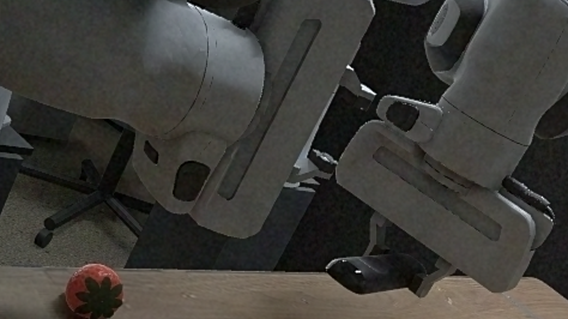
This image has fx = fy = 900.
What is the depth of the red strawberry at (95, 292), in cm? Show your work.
Real span ≈ 4.1 cm
Edge pixels: (66, 292), (123, 292)
Span in the image = 123 - 66 = 57 px
Distance from the camera = focal length × real span / span in the image = 900 × 4.1 / 57 = 64.7 cm
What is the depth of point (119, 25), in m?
0.512
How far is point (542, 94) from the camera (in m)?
0.751
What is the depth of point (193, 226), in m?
1.247
